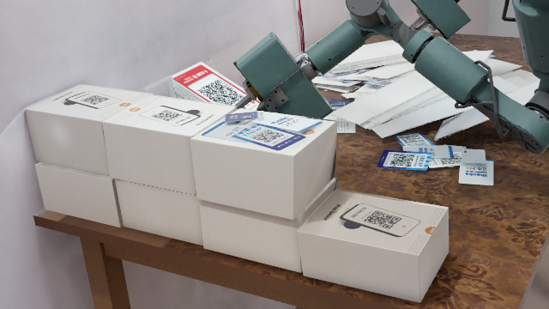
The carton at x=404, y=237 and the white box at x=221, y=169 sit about 257mm from each other.
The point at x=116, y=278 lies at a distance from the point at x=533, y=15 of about 818mm.
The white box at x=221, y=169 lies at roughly 975mm from the camera.
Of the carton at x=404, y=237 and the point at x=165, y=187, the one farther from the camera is the point at x=165, y=187.
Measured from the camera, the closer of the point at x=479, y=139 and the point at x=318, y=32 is the point at x=479, y=139.
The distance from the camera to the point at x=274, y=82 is 1112mm.
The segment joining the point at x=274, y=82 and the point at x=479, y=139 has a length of 449mm.
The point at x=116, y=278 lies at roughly 1271mm from the camera.
